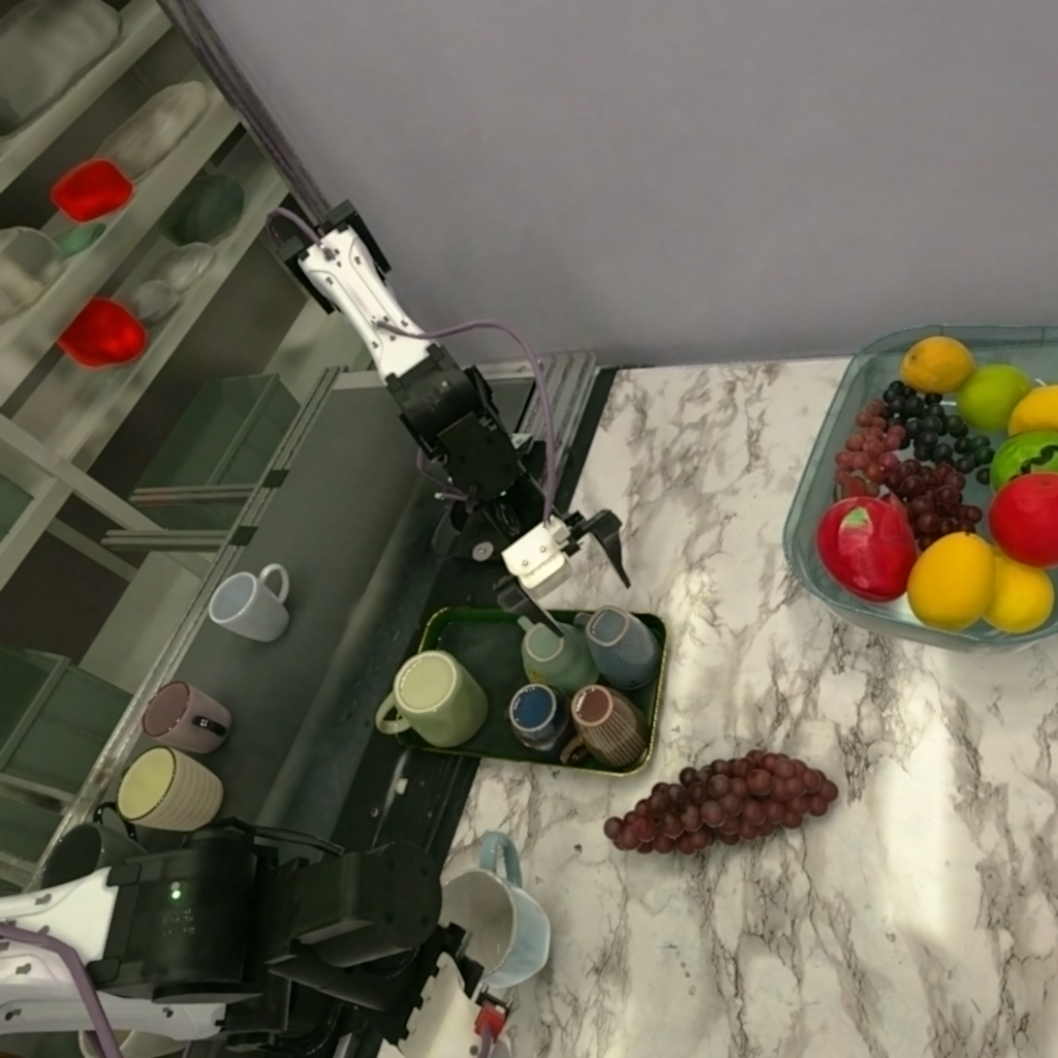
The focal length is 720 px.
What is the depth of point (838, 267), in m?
0.87
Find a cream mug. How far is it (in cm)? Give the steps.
Pixel: (183, 794)
Edges: (122, 776), (219, 805)
Apparent size = √((219 − 122)² + (805 − 776)²) = 101 px
Actual size ≈ 12.1 cm
Depth = focal length × actual size / apparent size = 720 × 12.1 / 101 = 86.3 cm
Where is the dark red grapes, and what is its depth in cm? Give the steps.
Pixel: (709, 801)
Edges: (604, 834), (825, 775)
Apparent size = √((825 − 604)² + (834 − 775)²) = 229 px
Actual size ≈ 20.5 cm
Depth = focal length × actual size / apparent size = 720 × 20.5 / 229 = 64.5 cm
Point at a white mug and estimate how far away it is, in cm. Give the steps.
Pixel: (263, 621)
Edges: (249, 573), (249, 637)
Apparent size = 637 − 573 = 64 px
Actual size ≈ 9.0 cm
Depth = focal length × actual size / apparent size = 720 × 9.0 / 64 = 101.2 cm
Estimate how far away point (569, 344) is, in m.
1.11
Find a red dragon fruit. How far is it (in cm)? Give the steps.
Pixel: (850, 545)
Edges: (848, 591), (885, 503)
Apparent size = √((885 − 848)² + (591 − 503)²) = 95 px
Actual size ≈ 9.4 cm
Depth = focal length × actual size / apparent size = 720 × 9.4 / 95 = 71.2 cm
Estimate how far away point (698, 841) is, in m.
0.64
